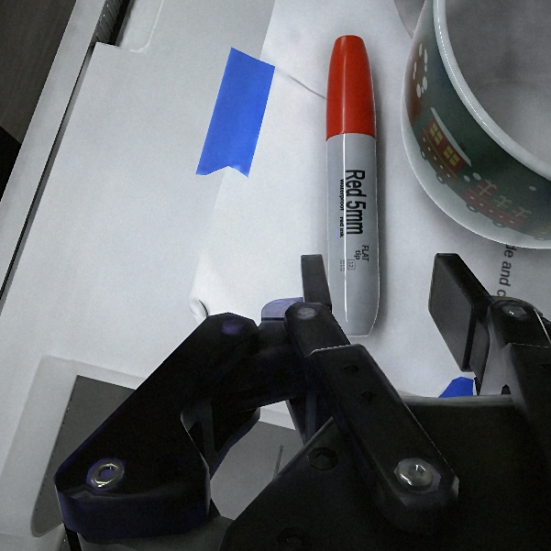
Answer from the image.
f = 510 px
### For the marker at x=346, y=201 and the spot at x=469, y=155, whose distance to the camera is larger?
The marker at x=346, y=201

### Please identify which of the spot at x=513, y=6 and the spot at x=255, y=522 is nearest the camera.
The spot at x=255, y=522

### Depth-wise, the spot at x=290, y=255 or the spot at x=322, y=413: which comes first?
The spot at x=322, y=413

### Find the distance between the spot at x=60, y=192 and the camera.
24 centimeters

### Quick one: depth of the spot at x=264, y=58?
25 centimeters

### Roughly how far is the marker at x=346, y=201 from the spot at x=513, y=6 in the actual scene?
11 centimeters

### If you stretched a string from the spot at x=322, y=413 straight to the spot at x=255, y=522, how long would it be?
3 centimeters

